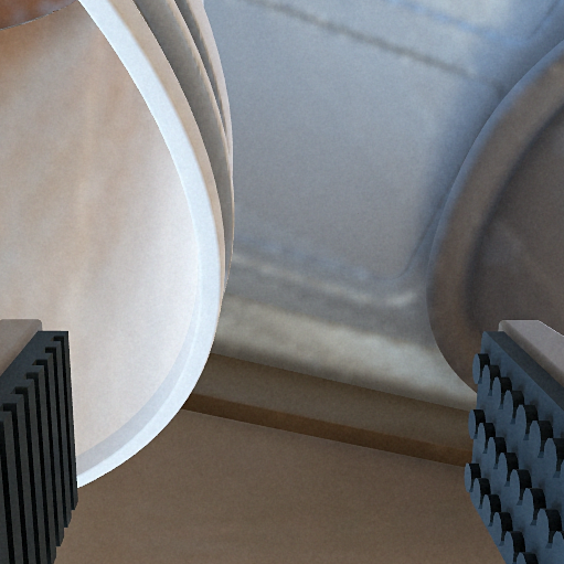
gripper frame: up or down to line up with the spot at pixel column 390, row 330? Down.
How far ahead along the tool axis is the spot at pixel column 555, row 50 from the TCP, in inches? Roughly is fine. 9 in.
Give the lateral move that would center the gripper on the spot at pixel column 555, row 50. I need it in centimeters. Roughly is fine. 10 cm right.
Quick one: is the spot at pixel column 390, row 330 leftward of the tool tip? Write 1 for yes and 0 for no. 0
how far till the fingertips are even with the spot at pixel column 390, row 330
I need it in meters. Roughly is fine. 0.36 m.
